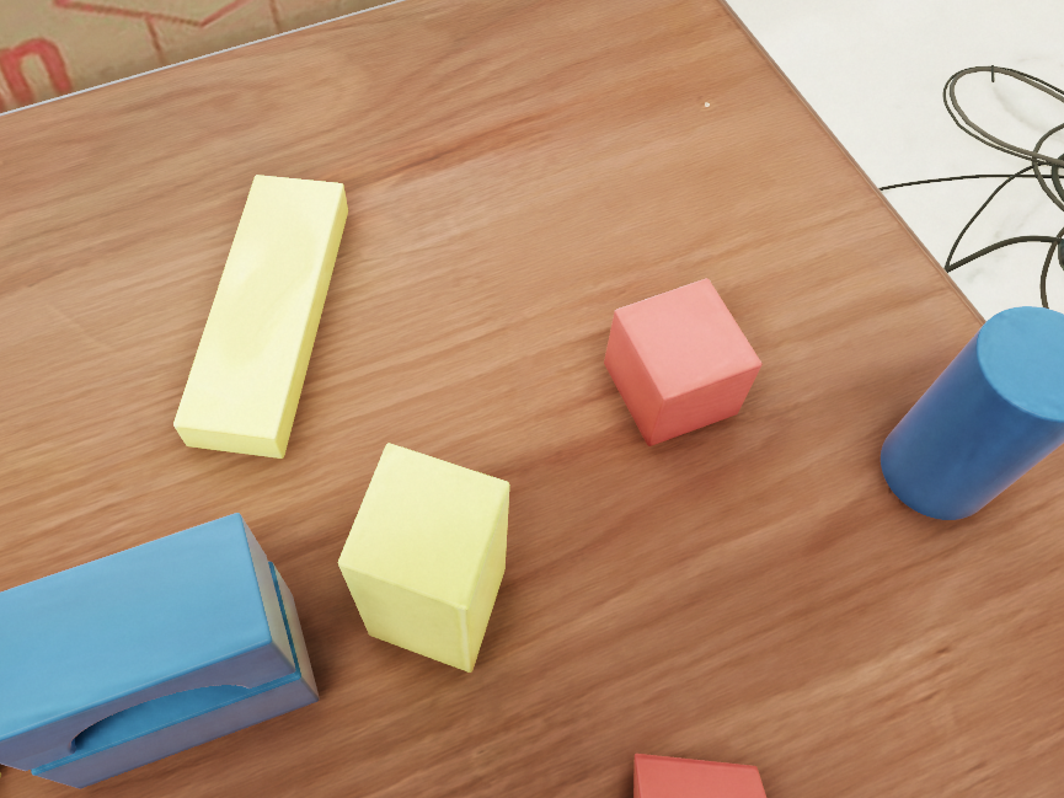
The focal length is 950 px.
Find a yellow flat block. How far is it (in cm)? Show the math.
Location: (263, 395)
Endpoints: (214, 301), (317, 328)
Apparent span = sqrt((317 - 214)**2 + (328 - 301)**2) = 106 px
Physical span ~ 3.1 cm
Depth = focal length * physical span / apparent span = 950 * 3.1 / 106 = 27.8 cm
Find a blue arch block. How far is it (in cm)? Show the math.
Location: (14, 700)
Endpoints: (84, 564), (132, 706)
Apparent span = sqrt((132 - 84)**2 + (706 - 564)**2) = 150 px
Physical span ~ 3.0 cm
Depth = focal length * physical span / apparent span = 950 * 3.0 / 150 = 19.0 cm
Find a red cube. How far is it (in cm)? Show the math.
Location: (677, 344)
Endpoints: (657, 295), (705, 425)
Apparent span = sqrt((705 - 657)**2 + (425 - 295)**2) = 139 px
Physical span ~ 4.0 cm
Depth = focal length * physical span / apparent span = 950 * 4.0 / 139 = 27.3 cm
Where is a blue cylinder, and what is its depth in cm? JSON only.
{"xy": [1024, 414], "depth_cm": 20.6}
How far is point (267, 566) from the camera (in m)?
0.22
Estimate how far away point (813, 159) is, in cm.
32.2
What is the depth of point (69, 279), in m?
0.30
